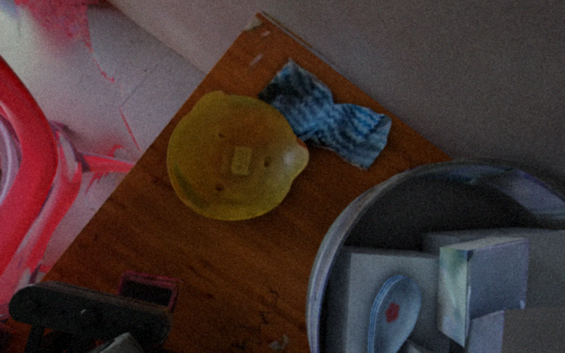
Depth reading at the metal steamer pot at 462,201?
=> 40.1 cm
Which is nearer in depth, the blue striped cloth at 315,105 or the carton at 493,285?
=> the carton
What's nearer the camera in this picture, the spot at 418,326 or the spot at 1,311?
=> the spot at 418,326
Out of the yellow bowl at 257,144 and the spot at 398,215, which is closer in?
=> the spot at 398,215
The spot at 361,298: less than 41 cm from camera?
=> yes
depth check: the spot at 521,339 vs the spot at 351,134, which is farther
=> the spot at 351,134
